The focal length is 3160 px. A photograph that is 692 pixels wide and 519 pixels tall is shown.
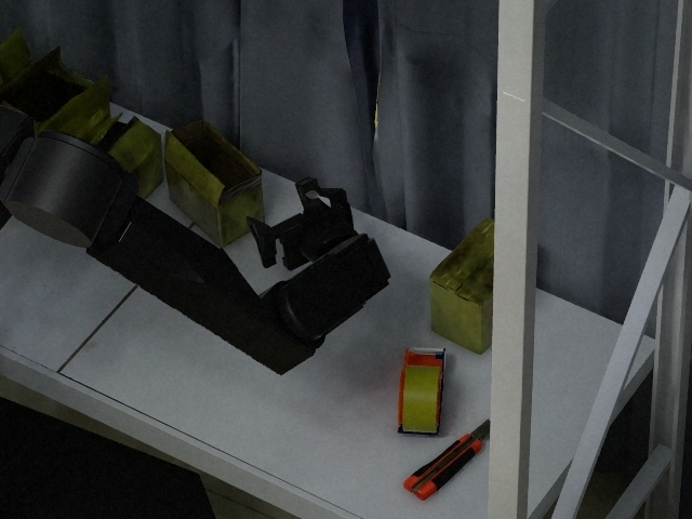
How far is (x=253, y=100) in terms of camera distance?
462.8 centimetres

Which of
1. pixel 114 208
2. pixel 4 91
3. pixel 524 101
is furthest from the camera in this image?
pixel 4 91

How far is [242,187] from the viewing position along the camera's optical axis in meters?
4.53

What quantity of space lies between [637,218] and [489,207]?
219 millimetres

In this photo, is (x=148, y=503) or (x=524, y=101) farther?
(x=148, y=503)

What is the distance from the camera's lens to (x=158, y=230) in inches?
155.52

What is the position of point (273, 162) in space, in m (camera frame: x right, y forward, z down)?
(-0.108, 4.692, -0.144)

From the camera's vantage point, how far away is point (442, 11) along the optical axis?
168.71 inches

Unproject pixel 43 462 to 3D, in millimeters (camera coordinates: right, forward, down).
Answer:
(-438, 4576, 294)

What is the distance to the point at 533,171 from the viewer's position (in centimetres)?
359.0

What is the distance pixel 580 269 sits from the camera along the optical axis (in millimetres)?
4544

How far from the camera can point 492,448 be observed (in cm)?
396.4

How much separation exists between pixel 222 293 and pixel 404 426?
1.441 ft

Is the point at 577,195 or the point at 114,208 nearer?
the point at 114,208

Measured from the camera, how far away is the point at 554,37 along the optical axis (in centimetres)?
419.8

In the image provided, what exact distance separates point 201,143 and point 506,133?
45.30 inches

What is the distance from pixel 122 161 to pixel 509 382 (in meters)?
0.94

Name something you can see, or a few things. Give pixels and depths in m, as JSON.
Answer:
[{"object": "olive-green cardboard box", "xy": [204, 163], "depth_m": 4.671}]
